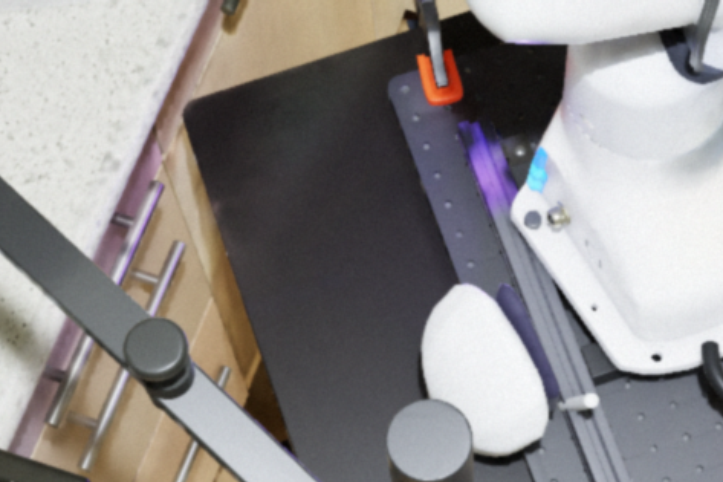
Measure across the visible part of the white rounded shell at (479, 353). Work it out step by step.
Real size ≈ 11.4 cm
Edge pixels: (438, 301), (542, 434)
Apparent size = √((542 - 438)² + (434 - 301)²) = 169 px
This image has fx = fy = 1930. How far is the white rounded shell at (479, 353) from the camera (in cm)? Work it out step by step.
Depth = focal length · real size / apparent size = 1930 · 11.4 / 169 = 130.2 cm
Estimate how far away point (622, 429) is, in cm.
138.9
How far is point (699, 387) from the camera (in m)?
1.402
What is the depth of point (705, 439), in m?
1.388
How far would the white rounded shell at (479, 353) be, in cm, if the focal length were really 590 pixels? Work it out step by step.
Depth = focal length · real size / apparent size = 590 · 11.4 / 169 = 39.8 cm
